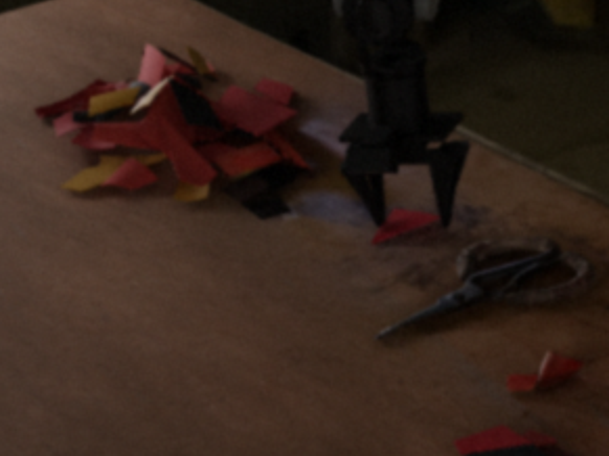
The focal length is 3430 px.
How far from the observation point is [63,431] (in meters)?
2.888

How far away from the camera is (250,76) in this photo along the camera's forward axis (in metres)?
3.578

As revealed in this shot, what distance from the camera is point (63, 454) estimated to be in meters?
2.851

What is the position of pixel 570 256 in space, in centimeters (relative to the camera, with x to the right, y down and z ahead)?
(24.2, 2.6, 312.9)

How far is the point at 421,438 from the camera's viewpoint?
2851 millimetres

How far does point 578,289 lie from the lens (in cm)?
307.3

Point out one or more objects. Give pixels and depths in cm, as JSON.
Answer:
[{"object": "scissors", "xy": [471, 291], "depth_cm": 307.8}]

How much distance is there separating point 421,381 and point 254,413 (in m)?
0.150

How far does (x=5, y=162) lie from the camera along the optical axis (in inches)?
133.95

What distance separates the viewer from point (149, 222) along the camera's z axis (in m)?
3.261

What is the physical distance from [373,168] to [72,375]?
34.2 centimetres

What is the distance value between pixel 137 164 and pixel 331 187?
0.633ft

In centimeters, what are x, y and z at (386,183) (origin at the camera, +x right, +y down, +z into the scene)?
(7.9, -4.4, 332.3)

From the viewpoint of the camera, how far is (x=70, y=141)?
135.55 inches

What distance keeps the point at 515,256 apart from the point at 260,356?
298mm
